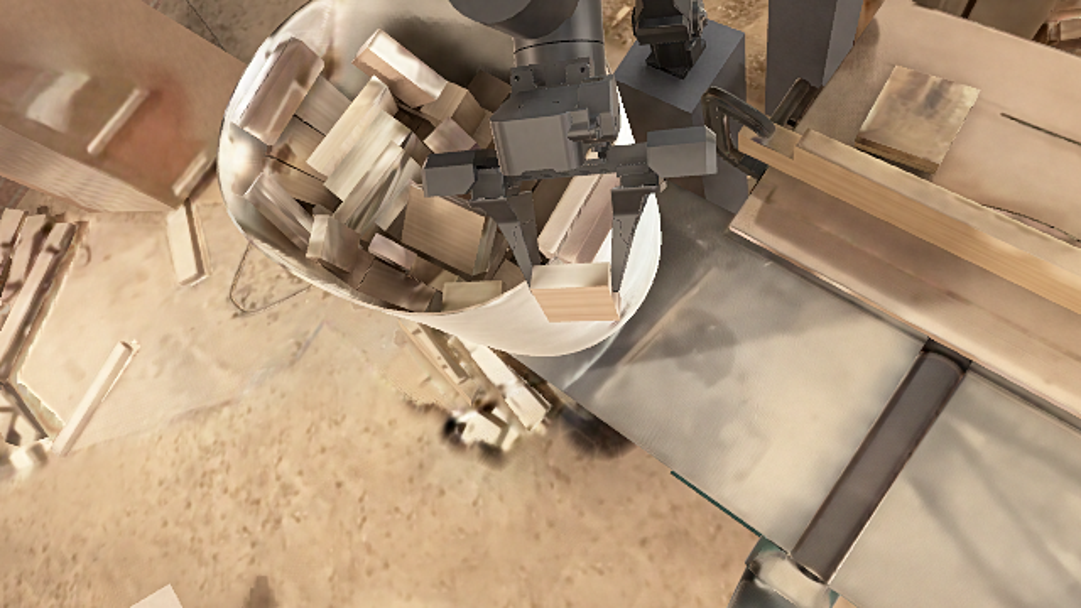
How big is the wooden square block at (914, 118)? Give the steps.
Physical span ~ 10.7 cm
Edges: (895, 155), (937, 77)
Span in pixels = sqrt((937 - 895)**2 + (155 - 77)**2) = 89 px
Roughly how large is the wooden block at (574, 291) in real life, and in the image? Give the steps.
Physical span ~ 5.3 cm
Edges: (533, 293), (612, 291)
Span in pixels = sqrt((612 - 533)**2 + (293 - 291)**2) = 79 px
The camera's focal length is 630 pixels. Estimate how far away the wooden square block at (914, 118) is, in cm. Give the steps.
Depth = focal length * physical span / span in pixels = 630 * 10.7 / 89 = 75.7 cm
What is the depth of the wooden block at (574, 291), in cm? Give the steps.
Depth = focal length * physical span / span in pixels = 630 * 5.3 / 79 = 42.3 cm
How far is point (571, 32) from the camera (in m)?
0.37
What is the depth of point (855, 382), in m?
0.76
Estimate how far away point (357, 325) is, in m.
1.98
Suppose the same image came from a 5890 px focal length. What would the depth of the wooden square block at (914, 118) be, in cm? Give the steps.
Depth = focal length * physical span / span in pixels = 5890 * 10.7 / 89 = 708.1 cm
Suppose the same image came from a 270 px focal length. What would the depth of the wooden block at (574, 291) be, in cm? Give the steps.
Depth = focal length * physical span / span in pixels = 270 * 5.3 / 79 = 18.1 cm
